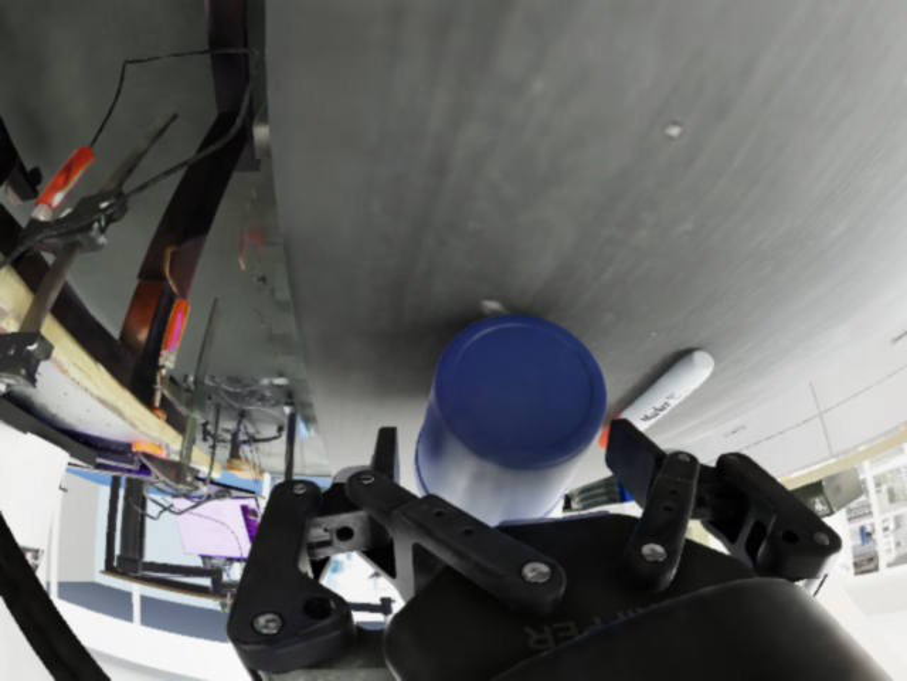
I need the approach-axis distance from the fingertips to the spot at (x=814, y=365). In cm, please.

4.1 cm

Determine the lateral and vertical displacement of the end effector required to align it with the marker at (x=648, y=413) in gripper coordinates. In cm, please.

right by 9.6 cm / down by 1.4 cm

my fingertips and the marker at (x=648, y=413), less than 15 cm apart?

yes

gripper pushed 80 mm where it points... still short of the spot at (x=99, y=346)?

yes

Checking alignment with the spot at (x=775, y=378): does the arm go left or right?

right

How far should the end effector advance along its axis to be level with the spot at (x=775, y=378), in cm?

5.4 cm

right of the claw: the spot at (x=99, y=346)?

no

